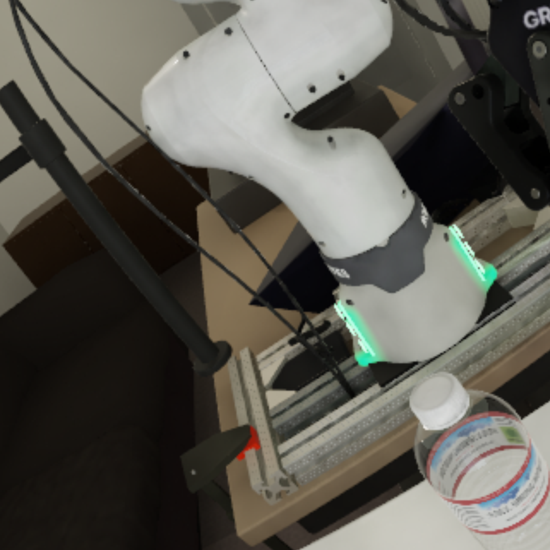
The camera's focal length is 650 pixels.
1. Roughly how much farther back than the spot at pixel (549, 16) is the water bottle at (542, 521) (mm)?
approx. 151 millimetres
2. Please identify which of the spot at pixel (424, 180) and the spot at pixel (525, 316) is nearest the camera.
the spot at pixel (525, 316)
3. How far away from the viewer does the spot at pixel (430, 367) sit (mm)?
approx. 652 millimetres
